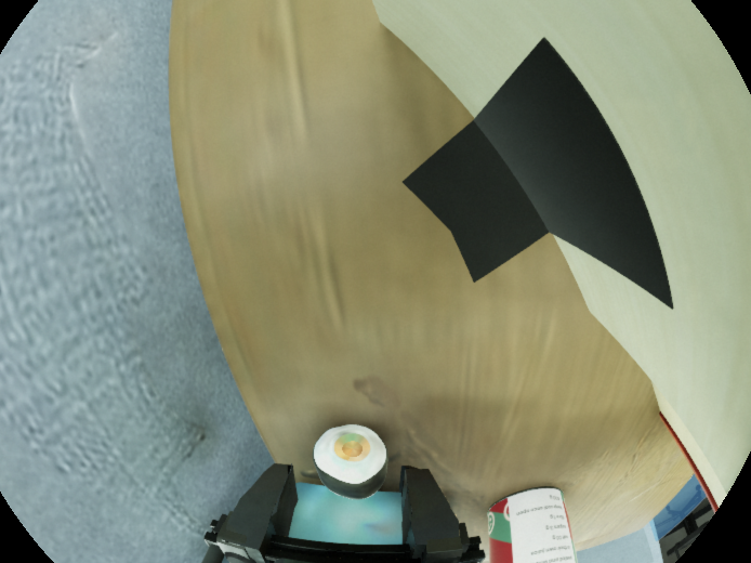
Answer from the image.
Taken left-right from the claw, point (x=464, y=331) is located 45 mm to the right.
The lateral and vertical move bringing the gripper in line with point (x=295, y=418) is 30 mm to the left and 9 mm up.
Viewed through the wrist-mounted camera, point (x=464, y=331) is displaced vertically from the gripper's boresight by 70 mm up.
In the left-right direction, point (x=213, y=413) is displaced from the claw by 71 mm to the left.
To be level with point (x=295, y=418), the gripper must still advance 34 mm.
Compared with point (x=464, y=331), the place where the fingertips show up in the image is lower.
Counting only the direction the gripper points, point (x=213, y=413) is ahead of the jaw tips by 18 mm.
